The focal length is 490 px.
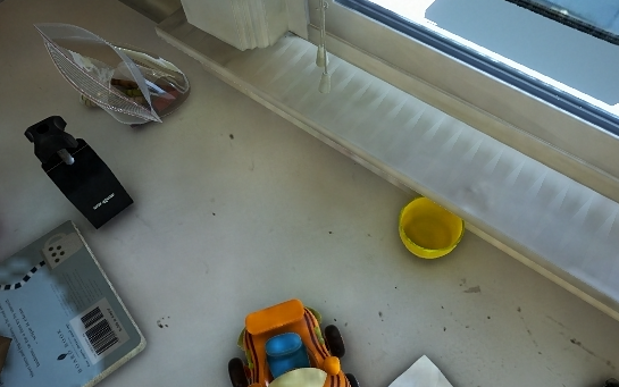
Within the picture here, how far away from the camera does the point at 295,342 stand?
1.258 feet

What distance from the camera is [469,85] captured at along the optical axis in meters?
0.433

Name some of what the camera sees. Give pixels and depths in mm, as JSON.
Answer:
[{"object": "black clamp", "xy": [73, 175], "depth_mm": 460}, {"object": "clear plastic zip bag", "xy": [82, 51], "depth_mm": 566}, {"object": "orange toy car", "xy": [297, 379], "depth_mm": 355}]

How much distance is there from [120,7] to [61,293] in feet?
1.390

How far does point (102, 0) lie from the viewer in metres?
0.701

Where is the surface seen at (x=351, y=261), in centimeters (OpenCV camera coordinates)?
(4.0, 6.6, 47.5)

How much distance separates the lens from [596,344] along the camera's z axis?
42.3 cm

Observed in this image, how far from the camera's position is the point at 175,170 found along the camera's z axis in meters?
0.542

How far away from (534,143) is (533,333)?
165mm

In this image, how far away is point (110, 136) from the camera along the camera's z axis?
0.573 m

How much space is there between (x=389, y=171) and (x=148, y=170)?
268 millimetres

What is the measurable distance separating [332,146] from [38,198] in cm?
32.5

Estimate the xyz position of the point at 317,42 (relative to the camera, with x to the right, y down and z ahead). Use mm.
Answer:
(8, -159, 524)

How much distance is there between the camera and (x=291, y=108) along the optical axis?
0.485 meters

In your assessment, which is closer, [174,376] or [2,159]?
[174,376]

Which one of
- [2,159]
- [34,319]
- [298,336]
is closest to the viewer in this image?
[298,336]

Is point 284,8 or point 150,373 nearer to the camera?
point 150,373

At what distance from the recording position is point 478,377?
1.360ft
